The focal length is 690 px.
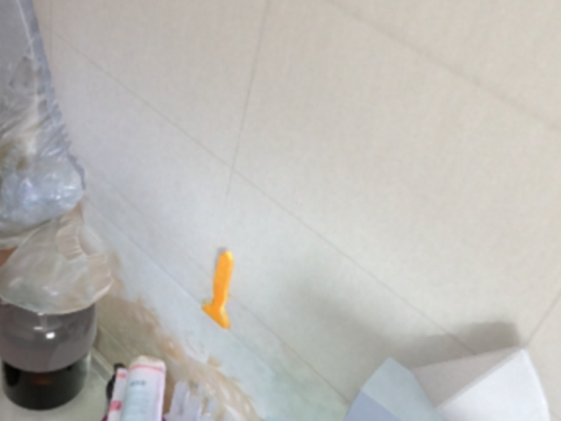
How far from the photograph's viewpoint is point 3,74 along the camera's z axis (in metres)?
1.208

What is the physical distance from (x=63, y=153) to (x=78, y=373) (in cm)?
48.4

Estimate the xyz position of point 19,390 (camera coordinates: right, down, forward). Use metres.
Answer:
(-0.529, 0.364, 1.411)

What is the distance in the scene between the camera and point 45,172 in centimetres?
122.5

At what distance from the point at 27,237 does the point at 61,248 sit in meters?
0.086

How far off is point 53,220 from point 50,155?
0.450 ft

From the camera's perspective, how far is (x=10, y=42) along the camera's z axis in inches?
46.87

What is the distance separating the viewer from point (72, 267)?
122.0cm

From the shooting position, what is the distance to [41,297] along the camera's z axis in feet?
3.884

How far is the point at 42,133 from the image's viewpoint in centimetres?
122.2

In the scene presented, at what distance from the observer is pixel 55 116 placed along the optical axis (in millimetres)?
1244

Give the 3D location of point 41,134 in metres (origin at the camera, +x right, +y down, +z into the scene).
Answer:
(-0.424, -0.134, 1.221)

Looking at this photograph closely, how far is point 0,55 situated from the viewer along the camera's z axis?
1200 millimetres

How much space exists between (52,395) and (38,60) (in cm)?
68.1
